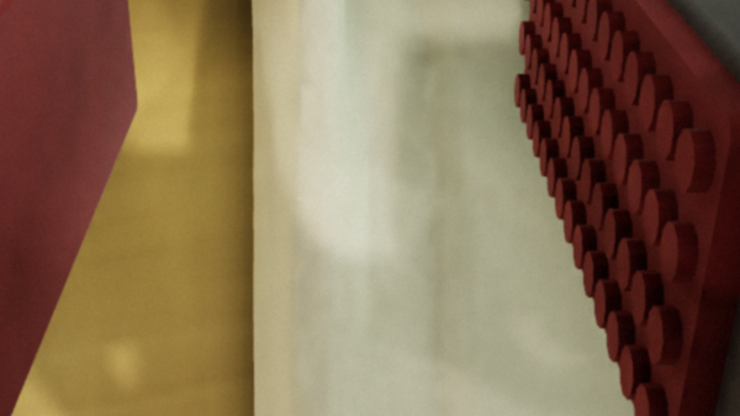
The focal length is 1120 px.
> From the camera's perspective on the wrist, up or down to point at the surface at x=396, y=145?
down
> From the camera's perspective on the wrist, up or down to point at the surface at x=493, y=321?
down
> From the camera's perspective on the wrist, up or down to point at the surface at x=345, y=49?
down
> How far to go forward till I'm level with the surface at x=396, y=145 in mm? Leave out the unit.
24
